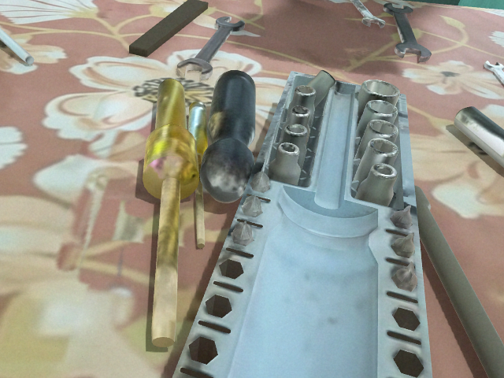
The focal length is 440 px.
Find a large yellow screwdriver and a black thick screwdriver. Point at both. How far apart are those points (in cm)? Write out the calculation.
Large yellow screwdriver: pixel (164, 174), depth: about 16.5 cm
Black thick screwdriver: pixel (234, 175), depth: about 16.5 cm
Gap in the image plane: about 2.6 cm
Depth gap = 16.5 - 16.5 = 0.0 cm
Distance = sqrt(gap in the image plane^2 + depth gap^2) = sqrt(2.6^2 + 0.0^2) = 2.6 cm
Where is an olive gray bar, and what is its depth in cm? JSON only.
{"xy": [497, 353], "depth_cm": 12.7}
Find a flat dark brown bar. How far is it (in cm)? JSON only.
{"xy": [148, 46], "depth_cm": 28.0}
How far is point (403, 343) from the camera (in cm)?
11.3
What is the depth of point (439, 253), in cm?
15.7
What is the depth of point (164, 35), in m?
0.29
